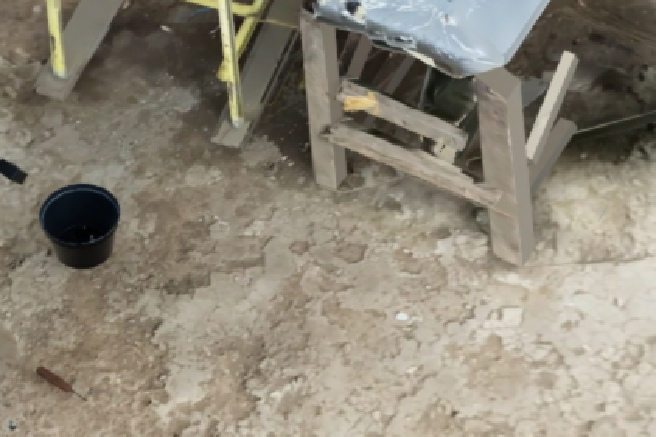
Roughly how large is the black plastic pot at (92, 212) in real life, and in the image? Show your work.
Actual size ≈ 15.7 cm
Edges: (79, 183), (79, 268)
Apparent size = 268 - 183 = 85 px
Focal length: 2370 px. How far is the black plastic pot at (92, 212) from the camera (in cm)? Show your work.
Depth = focal length · actual size / apparent size = 2370 · 15.7 / 85 = 437.8 cm
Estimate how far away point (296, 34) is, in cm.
467.9
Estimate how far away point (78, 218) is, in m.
4.360
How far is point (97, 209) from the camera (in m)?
4.341
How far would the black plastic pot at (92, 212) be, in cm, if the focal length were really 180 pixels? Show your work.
Depth = focal length · actual size / apparent size = 180 · 15.7 / 85 = 33.2 cm
